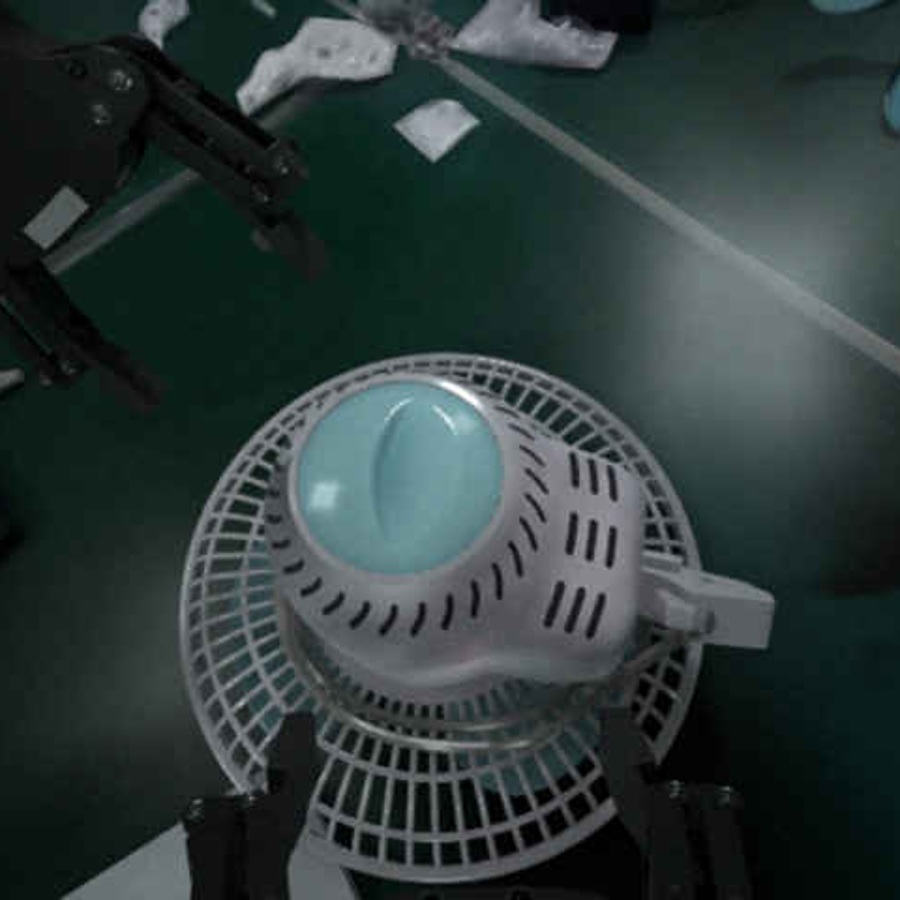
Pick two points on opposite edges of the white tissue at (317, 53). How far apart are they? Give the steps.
Physical size ≈ 11.4 cm
Edge pixels: (247, 75), (387, 33)
Size in the image = √((387 - 247)² + (75 - 33)²) = 146 px
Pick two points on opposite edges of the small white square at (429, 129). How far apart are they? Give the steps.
Physical size ≈ 4.2 cm
Edge pixels: (412, 144), (459, 104)
Size in the image = √((459 - 412)² + (144 - 104)²) = 62 px
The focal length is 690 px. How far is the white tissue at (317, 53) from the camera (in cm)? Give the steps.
Distance = focal length × physical size / size in the image = 690 × 11.4 / 146 = 53.9 cm
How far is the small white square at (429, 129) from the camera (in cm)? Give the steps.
Distance = focal length × physical size / size in the image = 690 × 4.2 / 62 = 46.7 cm
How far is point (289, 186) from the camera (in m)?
0.202
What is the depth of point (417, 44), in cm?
49.6
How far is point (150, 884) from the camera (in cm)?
28.0
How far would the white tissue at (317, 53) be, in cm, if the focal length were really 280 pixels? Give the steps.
Distance = focal length × physical size / size in the image = 280 × 11.4 / 146 = 21.9 cm
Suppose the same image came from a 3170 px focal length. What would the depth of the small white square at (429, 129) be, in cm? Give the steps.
Distance = focal length × physical size / size in the image = 3170 × 4.2 / 62 = 214.7 cm
